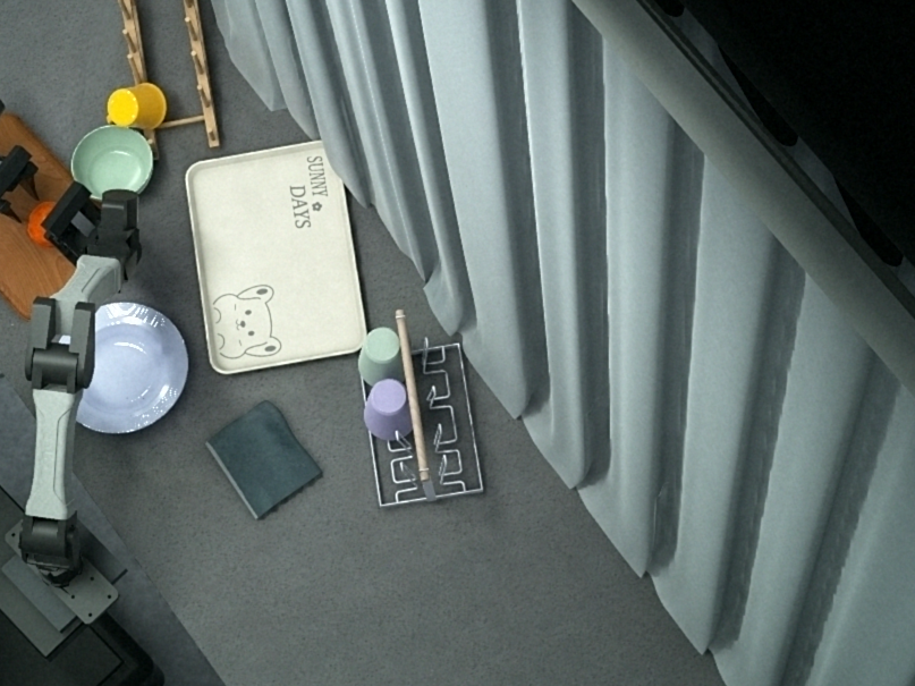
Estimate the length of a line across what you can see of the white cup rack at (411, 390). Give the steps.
Actual span ≈ 30.6 cm
Edge pixels: (403, 309), (431, 500)
Span in pixels = √((431 - 403)² + (500 - 309)²) = 193 px
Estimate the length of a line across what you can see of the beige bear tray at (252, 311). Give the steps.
Actual span ≈ 25.9 cm
Edge pixels: (197, 269), (352, 244)
Span in pixels = √((352 - 197)² + (269 - 244)²) = 157 px
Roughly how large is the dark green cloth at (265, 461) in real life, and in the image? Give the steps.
Actual span ≈ 15.4 cm
Edge pixels: (236, 419), (289, 495)
Span in pixels = √((289 - 236)² + (495 - 419)²) = 93 px
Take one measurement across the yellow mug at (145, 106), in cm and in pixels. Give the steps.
Actual span ≈ 9.9 cm
Edge pixels: (109, 101), (166, 109)
Span in pixels = √((166 - 109)² + (109 - 101)²) = 58 px
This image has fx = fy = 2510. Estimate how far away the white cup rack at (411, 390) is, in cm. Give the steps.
Depth = focal length × actual span / span in pixels = 2510 × 30.6 / 193 = 398.0 cm
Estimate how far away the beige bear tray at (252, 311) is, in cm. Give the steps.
Depth = focal length × actual span / span in pixels = 2510 × 25.9 / 157 = 414.1 cm
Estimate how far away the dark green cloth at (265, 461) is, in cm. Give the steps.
Depth = focal length × actual span / span in pixels = 2510 × 15.4 / 93 = 415.6 cm
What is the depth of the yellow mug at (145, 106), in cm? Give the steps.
Depth = focal length × actual span / span in pixels = 2510 × 9.9 / 58 = 428.4 cm
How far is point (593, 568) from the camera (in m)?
3.925
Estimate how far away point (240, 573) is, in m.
3.983
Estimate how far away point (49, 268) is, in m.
4.163
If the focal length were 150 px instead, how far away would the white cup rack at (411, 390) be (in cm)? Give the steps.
Depth = focal length × actual span / span in pixels = 150 × 30.6 / 193 = 23.8 cm
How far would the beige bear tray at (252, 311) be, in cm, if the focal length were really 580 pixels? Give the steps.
Depth = focal length × actual span / span in pixels = 580 × 25.9 / 157 = 95.7 cm
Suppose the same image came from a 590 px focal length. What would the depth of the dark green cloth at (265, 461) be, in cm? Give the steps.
Depth = focal length × actual span / span in pixels = 590 × 15.4 / 93 = 97.7 cm
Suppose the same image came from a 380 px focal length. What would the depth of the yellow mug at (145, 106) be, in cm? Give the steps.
Depth = focal length × actual span / span in pixels = 380 × 9.9 / 58 = 64.9 cm
